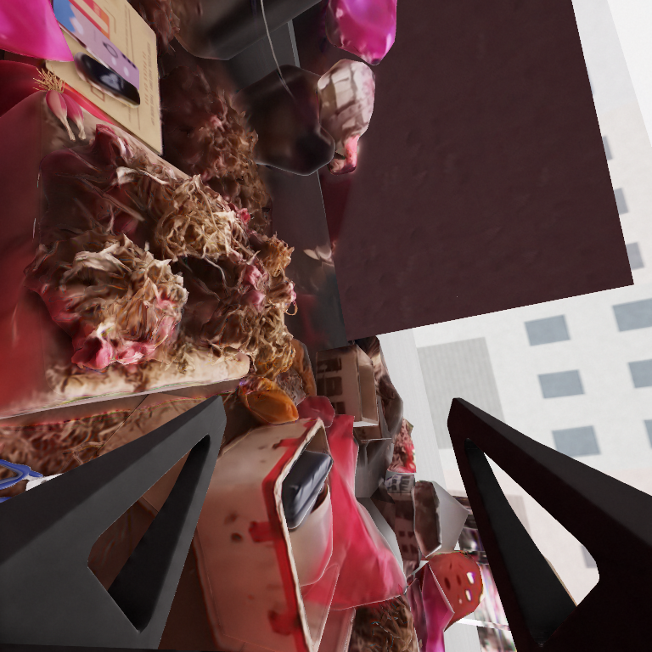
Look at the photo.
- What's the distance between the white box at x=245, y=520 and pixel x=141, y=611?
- The real-world distance between the white box at x=245, y=520 and pixel x=141, y=611 is approximately 30.2 in.
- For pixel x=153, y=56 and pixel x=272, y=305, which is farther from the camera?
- Ranking pixel x=153, y=56 and pixel x=272, y=305 by depth, the farther comes out as pixel x=153, y=56.
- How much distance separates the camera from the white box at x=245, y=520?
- The distance between the lens and the white box at x=245, y=520 is 27.7 in.
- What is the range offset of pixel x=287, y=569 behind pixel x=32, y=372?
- How much farther pixel x=287, y=569 is than pixel x=32, y=372 from the camera: 13.5 in.
